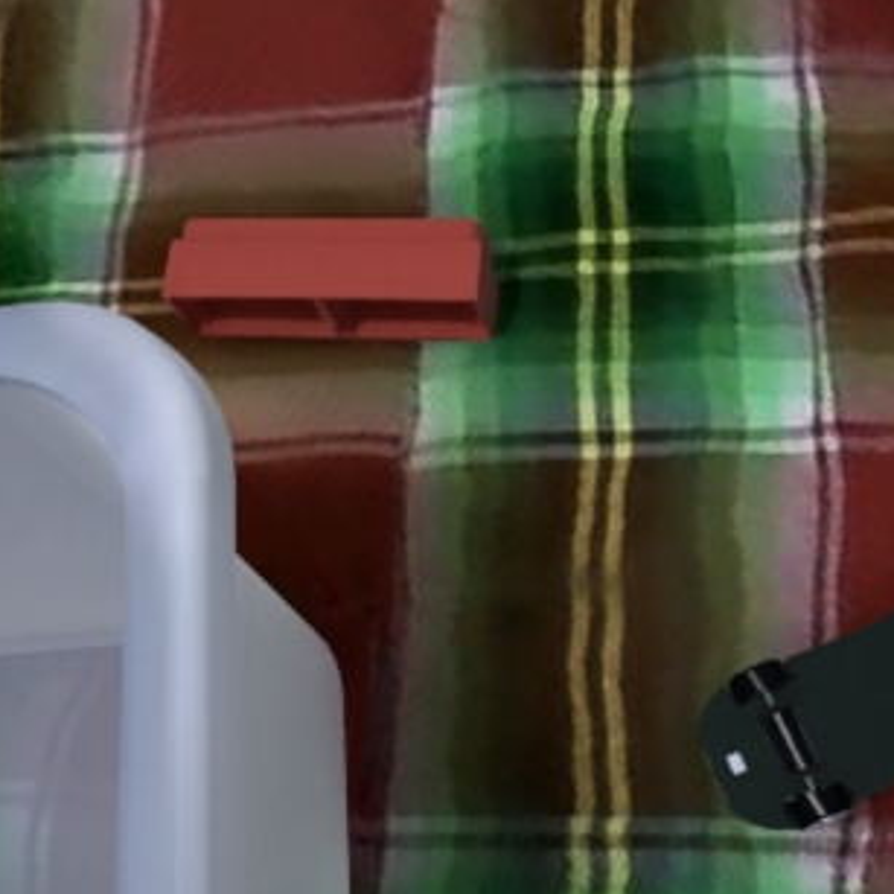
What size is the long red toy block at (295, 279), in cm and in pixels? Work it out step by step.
Physical span ≈ 7.0 cm
Opposite edges: (163, 279), (497, 279)
Apparent span = 497 − 163 = 334 px
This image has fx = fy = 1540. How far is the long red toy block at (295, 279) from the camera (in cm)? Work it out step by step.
Distance = focal length × physical span / apparent span = 1540 × 7.0 / 334 = 32.3 cm
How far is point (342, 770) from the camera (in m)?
0.29
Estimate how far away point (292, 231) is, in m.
0.32
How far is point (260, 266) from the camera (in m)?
0.32
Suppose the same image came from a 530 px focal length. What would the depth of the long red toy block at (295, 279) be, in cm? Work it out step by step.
Distance = focal length × physical span / apparent span = 530 × 7.0 / 334 = 11.1 cm
